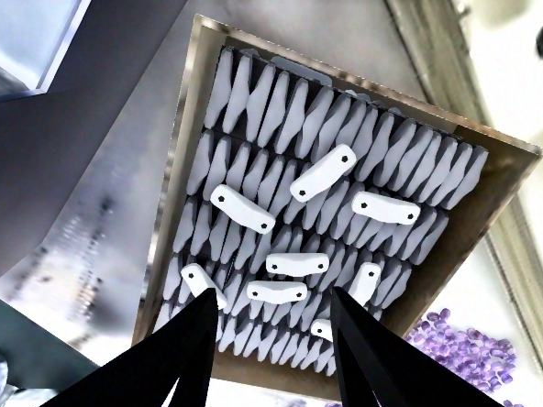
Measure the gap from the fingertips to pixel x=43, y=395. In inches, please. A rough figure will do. 10 inches.
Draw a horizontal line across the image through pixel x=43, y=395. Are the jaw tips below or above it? In the image, the jaw tips are above pixel x=43, y=395.
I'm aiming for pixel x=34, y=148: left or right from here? Left.
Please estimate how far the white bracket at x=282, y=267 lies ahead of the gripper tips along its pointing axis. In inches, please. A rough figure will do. 1 inch.
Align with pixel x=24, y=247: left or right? Left.
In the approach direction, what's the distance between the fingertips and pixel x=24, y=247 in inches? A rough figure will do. 2 inches.
